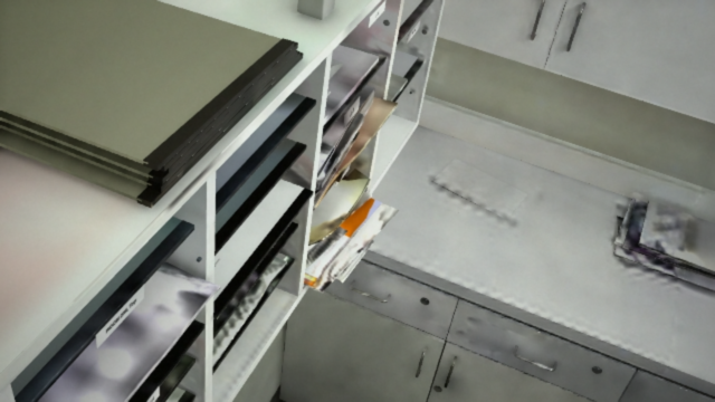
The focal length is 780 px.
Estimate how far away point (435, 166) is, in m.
2.240
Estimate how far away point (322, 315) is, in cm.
216.2
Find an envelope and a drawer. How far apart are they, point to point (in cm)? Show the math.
Envelope: at (355, 176), depth ~ 121.1 cm
Drawer: at (554, 366), depth ~ 190.2 cm
Gap in the image plane ~ 65.8 cm
Depth gap = 190.2 - 121.1 = 69.1 cm
Straight-line distance = sqrt(gap in the image plane**2 + depth gap**2) = sqrt(65.8**2 + 69.1**2) = 95.4 cm
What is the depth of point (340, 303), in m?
2.101
